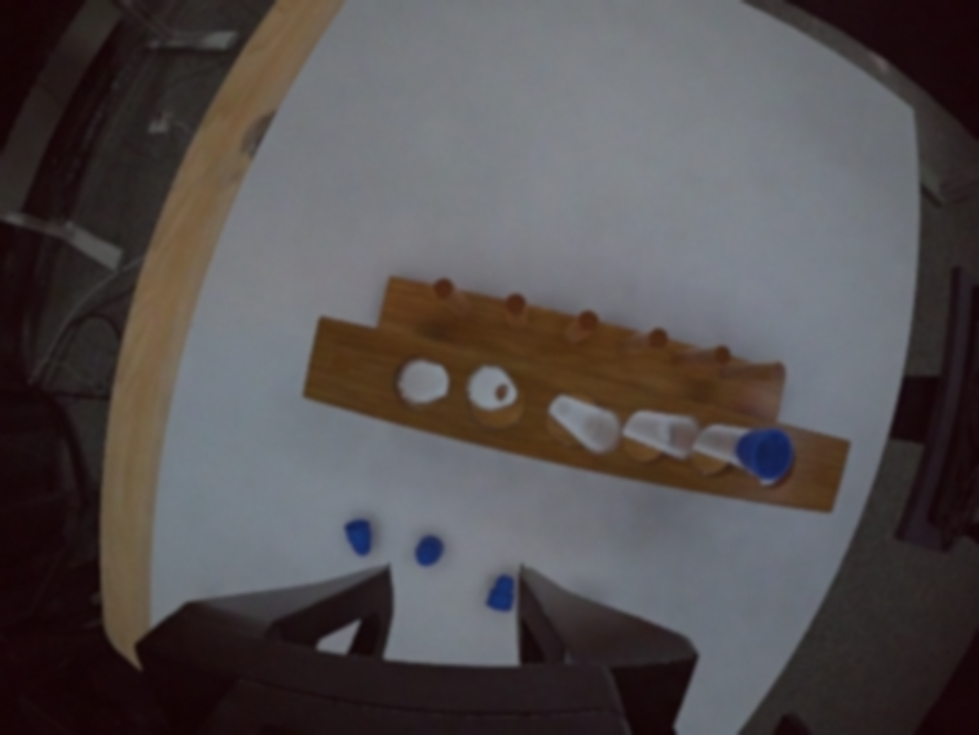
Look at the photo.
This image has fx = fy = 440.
alignment move for the clear test tube at (685, 439)?
Right by 3.1 inches, up by 1.6 inches.
Tell me the gap between the fingertips and the spot at (150, 291).
13.6 inches.
What is the current distance between the fingertips and the spot at (352, 159)?
9.9 inches.
Looking at the gripper, is the spot at (687, 324) off to its left or its right?
Right.
What's the forward offset of the clear test tube at (685, 439) from the fingertips along the tool axis?
0.9 inches.
From where this photo was taken, how far away is the spot at (687, 324)?
9.3 inches.
